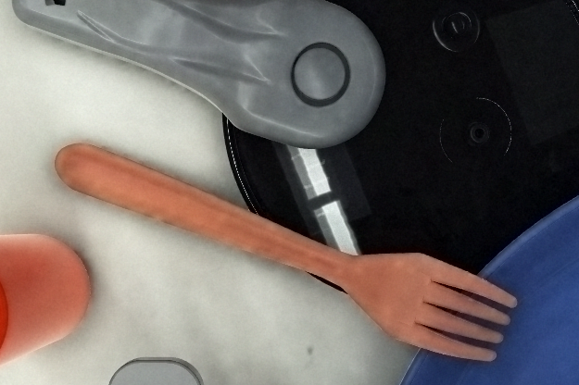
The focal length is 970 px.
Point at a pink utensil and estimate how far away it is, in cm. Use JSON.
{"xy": [406, 279], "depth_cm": 27.3}
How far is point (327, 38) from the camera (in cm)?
28.5
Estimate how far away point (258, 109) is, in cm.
28.6
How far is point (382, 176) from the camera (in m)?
0.295
